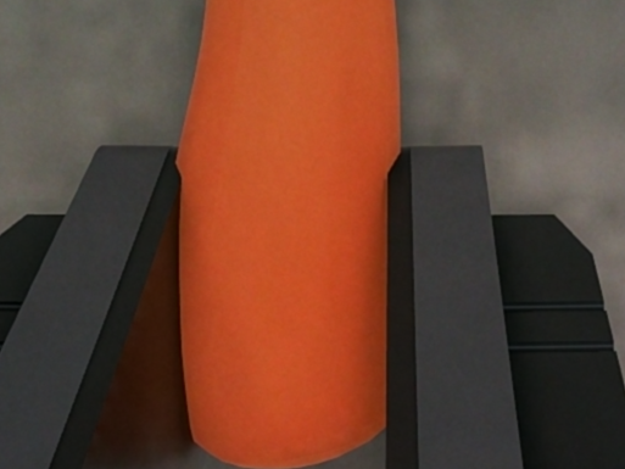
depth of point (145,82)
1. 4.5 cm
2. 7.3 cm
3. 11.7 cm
3
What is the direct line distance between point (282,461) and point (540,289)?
2.1 cm
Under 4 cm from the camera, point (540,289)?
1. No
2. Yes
1
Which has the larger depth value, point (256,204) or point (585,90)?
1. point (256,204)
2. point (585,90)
2
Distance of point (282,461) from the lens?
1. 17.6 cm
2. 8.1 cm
2
